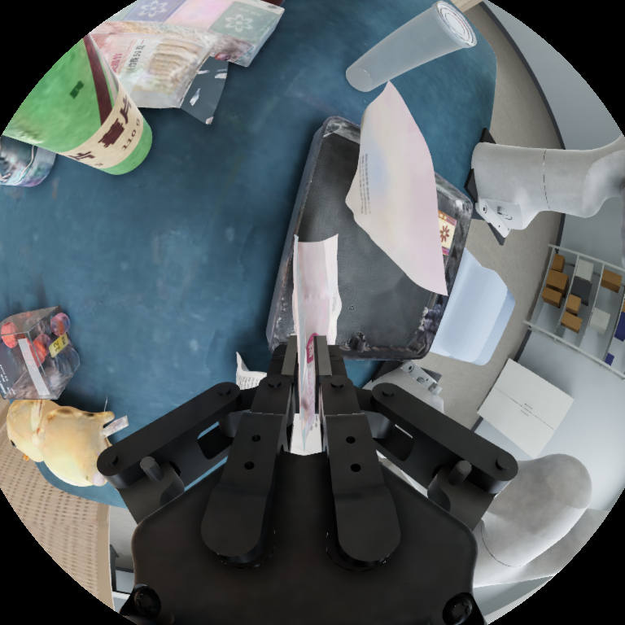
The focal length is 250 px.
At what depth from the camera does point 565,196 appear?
19.8 centimetres

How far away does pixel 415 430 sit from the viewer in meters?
0.066

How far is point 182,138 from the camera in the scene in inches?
7.25

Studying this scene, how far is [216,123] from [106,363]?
1.010 ft

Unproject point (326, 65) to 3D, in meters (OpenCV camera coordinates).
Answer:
(0.018, -0.307, 0.196)

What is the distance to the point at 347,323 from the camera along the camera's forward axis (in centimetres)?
33.5

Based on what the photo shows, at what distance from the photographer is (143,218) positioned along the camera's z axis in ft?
0.656

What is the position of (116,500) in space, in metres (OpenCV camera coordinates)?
(-0.424, 0.408, 0.299)

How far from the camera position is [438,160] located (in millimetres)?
302

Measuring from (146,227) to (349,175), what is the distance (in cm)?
23.5

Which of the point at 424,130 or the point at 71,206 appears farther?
the point at 424,130

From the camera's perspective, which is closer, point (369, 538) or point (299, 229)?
point (369, 538)

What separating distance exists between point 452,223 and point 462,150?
157 mm

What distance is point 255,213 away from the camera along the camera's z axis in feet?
0.805

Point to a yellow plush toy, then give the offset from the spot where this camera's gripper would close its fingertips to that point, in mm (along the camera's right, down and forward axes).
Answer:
(76, 447), offset (-275, 136, 36)

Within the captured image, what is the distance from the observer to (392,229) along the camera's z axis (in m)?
0.162

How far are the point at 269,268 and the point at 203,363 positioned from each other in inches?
5.63

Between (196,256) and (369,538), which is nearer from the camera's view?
(369,538)

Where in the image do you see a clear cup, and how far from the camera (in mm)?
(402, 54), 132 mm
